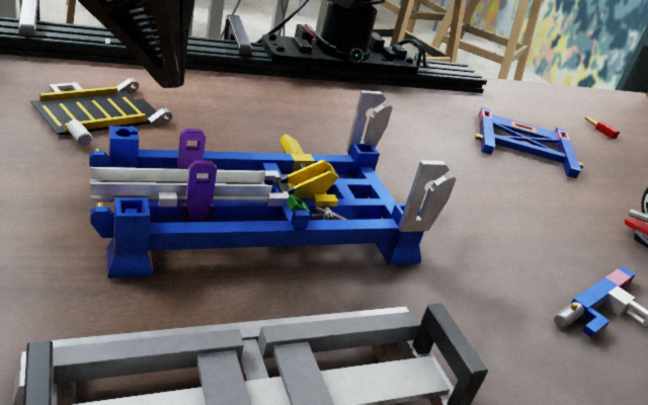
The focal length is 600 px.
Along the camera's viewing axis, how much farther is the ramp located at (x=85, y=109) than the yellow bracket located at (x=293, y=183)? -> 82 millimetres
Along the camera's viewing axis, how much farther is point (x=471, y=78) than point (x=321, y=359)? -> 457 millimetres
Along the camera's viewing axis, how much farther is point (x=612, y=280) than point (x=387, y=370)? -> 154 millimetres
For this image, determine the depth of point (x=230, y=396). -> 283 millimetres
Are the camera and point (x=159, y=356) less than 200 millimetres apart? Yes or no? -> no
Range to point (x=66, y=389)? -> 294 millimetres
